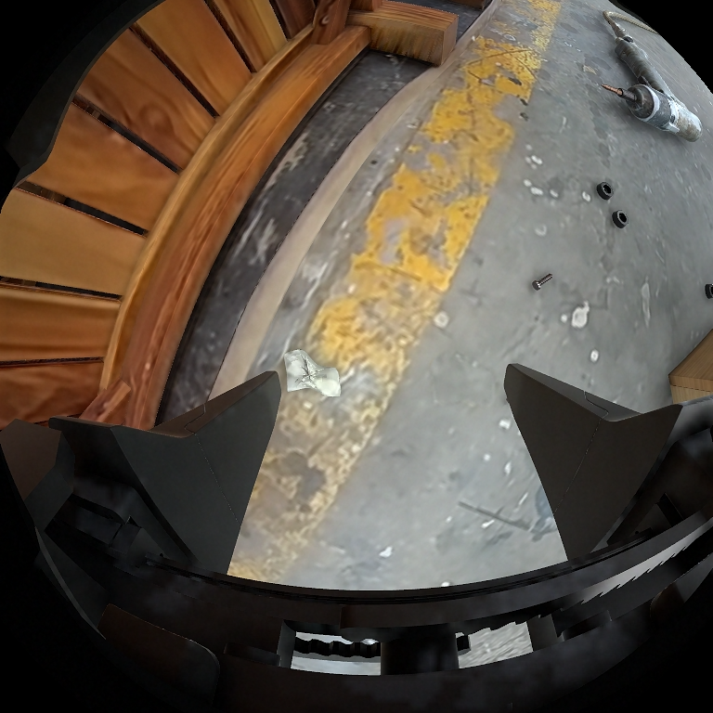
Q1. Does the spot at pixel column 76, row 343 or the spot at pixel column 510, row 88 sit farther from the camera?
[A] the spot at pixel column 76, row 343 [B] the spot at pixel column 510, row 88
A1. B

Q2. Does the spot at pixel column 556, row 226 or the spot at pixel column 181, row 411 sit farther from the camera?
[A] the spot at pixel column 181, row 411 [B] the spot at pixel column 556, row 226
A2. A

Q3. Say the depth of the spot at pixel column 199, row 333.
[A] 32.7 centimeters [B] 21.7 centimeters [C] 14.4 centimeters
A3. B

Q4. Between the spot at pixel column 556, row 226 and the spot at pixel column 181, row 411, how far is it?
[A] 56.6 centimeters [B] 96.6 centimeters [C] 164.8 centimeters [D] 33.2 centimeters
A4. D

